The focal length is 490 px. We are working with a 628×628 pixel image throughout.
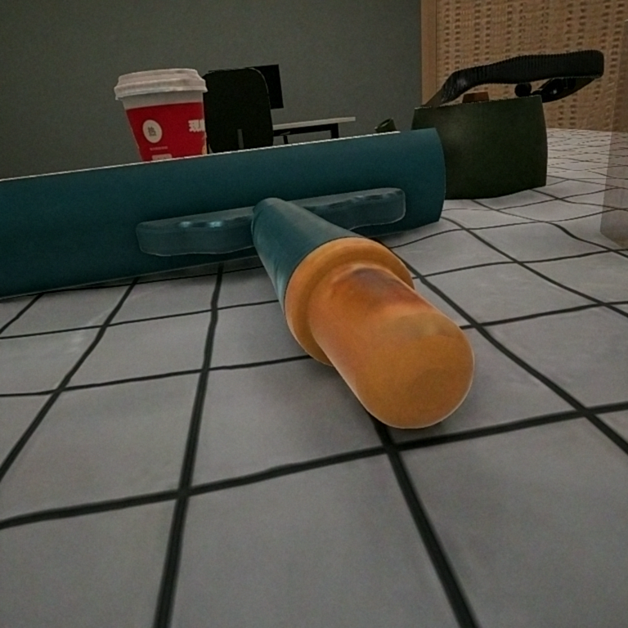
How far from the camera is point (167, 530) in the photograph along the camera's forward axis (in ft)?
0.261

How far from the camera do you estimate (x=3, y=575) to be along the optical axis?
7.5cm

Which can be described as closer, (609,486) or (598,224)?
(609,486)

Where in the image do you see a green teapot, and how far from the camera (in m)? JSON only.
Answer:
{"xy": [510, 142], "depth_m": 0.291}

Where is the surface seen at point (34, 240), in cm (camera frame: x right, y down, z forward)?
(-11.0, -2.9, 19.4)

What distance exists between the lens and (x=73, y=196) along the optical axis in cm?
19.5

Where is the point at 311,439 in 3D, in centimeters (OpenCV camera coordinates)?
(-0.1, 2.5, 9.6)

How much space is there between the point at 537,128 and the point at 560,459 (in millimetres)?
272

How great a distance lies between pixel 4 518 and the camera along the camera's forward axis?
0.282 ft

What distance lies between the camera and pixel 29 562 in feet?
0.252

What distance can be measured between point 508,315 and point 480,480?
72 mm

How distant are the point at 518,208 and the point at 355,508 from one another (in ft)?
0.785

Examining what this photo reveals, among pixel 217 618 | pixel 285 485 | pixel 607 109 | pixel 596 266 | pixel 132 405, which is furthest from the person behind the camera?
pixel 607 109

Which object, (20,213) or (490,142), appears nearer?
(20,213)

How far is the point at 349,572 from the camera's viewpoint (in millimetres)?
67

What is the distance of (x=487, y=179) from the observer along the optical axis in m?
0.297

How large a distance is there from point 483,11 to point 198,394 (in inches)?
45.27

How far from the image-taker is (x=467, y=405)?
10.0 centimetres
